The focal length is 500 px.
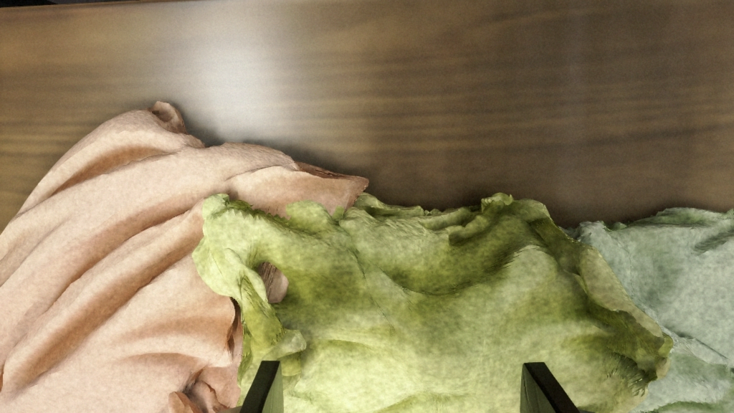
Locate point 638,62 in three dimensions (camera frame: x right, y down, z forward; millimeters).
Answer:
(123, -65, 226)

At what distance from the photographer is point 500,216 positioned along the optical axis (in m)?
0.23

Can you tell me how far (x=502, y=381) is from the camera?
0.695 feet

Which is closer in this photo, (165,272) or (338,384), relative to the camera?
(165,272)

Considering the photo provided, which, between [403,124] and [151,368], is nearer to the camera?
[151,368]

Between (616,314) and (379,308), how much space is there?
9.5cm

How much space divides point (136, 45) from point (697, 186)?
27.1 centimetres

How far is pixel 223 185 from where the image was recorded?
0.21 m

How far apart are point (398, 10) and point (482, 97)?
0.06 meters

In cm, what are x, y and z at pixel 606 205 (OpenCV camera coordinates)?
(11.5, -0.1, 23.9)

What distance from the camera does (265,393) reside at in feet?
0.50

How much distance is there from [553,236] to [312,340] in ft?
0.37

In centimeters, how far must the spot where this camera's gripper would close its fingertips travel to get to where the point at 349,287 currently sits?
3.8

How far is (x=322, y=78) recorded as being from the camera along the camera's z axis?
9.13 inches

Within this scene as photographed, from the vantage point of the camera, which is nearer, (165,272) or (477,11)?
(165,272)

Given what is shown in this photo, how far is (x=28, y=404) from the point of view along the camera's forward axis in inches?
8.26

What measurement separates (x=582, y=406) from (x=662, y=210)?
9.9 centimetres

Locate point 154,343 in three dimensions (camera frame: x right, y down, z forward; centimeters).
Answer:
(-8.6, 5.6, 20.2)

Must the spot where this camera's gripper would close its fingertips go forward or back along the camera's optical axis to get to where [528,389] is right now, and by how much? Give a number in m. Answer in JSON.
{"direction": "back", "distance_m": 0.023}

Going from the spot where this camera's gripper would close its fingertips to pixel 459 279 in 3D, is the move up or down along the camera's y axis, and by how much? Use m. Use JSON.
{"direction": "up", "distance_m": 0.031}

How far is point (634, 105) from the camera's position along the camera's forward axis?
0.23m

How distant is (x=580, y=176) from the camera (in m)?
0.24

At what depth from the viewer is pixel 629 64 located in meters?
0.23

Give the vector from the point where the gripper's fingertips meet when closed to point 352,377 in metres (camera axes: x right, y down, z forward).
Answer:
(-0.019, 0.013, 0.028)

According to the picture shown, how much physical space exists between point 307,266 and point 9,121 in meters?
0.17
